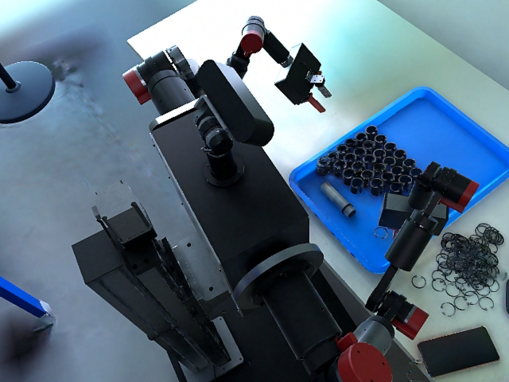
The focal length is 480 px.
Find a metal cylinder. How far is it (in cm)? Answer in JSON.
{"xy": [346, 210], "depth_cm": 129.9}
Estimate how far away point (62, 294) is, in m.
2.07
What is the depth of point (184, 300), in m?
0.96
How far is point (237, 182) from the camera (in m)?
0.80
